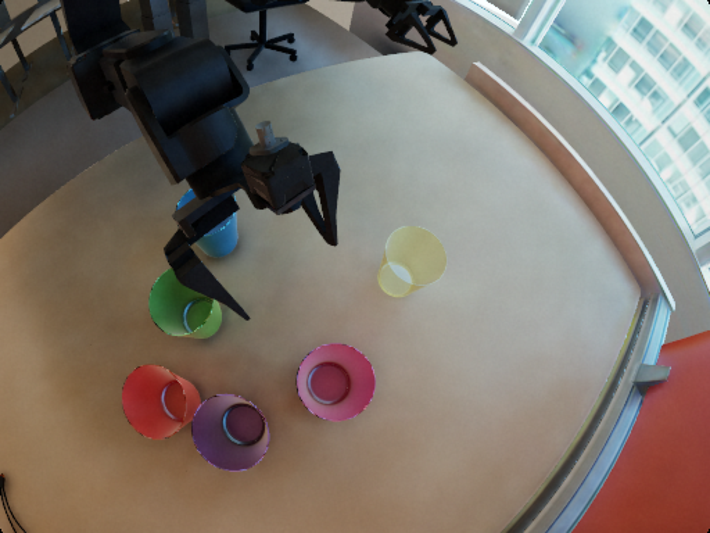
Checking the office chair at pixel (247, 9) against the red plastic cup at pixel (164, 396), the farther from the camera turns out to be the office chair.
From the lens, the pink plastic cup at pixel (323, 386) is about 35.3 cm away.
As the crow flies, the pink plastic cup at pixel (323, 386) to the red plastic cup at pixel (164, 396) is 20.7 cm.
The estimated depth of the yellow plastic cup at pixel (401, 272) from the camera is 43.3 cm.
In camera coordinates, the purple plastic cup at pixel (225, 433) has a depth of 30.4 cm.
